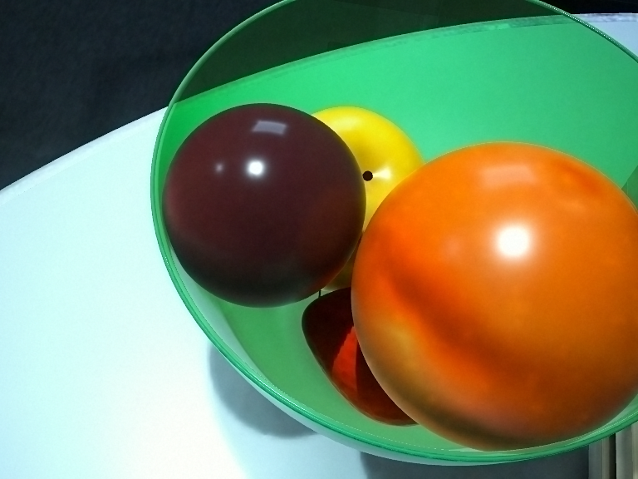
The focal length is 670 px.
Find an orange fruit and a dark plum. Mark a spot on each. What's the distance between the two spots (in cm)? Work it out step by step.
Orange fruit: pixel (454, 283), depth ~ 13.0 cm
Dark plum: pixel (236, 224), depth ~ 14.9 cm
Offset across the image ~ 4.7 cm
Depth offset = 14.9 - 13.0 = 1.9 cm
Total distance = sqrt(offset across the image**2 + depth offset**2) = sqrt(4.7**2 + 1.9**2) = 5.1 cm
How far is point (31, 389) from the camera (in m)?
0.223
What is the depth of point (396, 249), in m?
0.141
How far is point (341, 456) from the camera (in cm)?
21.6
